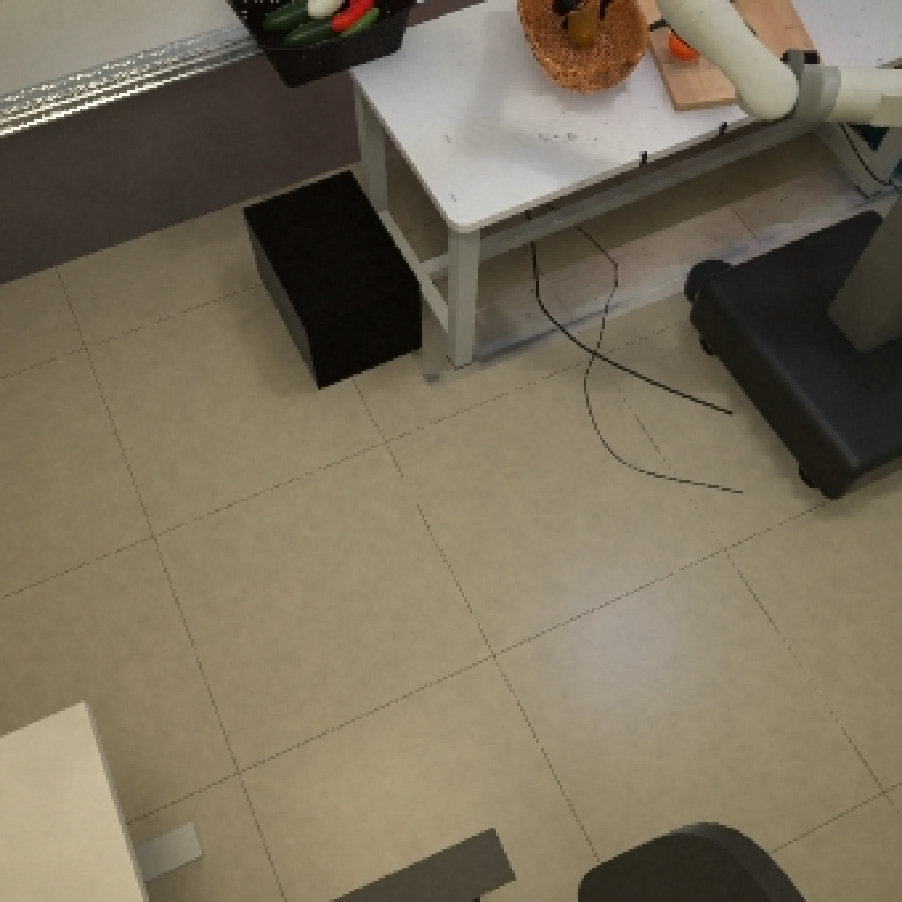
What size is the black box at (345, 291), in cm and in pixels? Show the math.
True span ≈ 48.7 cm
Edges: (294, 188), (381, 363)
Apparent span = √((381 - 294)² + (363 - 188)²) = 195 px
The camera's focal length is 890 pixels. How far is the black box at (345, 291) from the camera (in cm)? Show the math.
Distance = focal length · true span / apparent span = 890 · 48.7 / 195 = 222.3 cm
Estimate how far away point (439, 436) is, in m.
2.25
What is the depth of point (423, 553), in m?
2.11
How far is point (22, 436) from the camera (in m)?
2.26
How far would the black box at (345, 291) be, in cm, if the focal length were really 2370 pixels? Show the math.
Distance = focal length · true span / apparent span = 2370 · 48.7 / 195 = 591.9 cm
